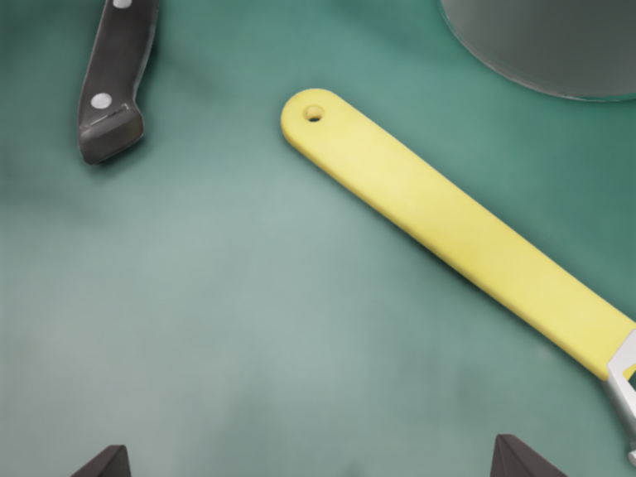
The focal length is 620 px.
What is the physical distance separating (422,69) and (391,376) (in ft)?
0.41

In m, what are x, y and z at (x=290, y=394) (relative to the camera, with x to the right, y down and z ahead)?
(-0.009, 0.048, 0.193)

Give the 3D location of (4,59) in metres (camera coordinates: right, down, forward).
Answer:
(-0.126, -0.072, 0.249)

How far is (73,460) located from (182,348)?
45 millimetres

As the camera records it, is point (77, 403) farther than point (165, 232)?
No

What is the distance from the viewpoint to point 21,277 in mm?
209

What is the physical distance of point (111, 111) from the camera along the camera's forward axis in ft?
0.71

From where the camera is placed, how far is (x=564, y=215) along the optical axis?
219 millimetres

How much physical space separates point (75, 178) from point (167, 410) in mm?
92

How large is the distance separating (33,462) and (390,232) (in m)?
0.13

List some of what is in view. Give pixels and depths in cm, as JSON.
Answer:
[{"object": "knife", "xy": [106, 109], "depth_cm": 21.8}, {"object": "yellow adjustable wrench", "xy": [613, 339], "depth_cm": 19.0}]

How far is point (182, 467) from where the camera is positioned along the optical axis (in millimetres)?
184

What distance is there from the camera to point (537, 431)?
18.8cm

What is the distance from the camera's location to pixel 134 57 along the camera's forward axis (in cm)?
23.1

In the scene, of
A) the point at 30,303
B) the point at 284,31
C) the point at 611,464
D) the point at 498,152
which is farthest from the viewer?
the point at 284,31

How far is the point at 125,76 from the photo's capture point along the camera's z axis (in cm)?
22.6

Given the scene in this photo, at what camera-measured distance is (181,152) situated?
9.08 inches

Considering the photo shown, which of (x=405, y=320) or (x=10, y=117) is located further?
(x=10, y=117)
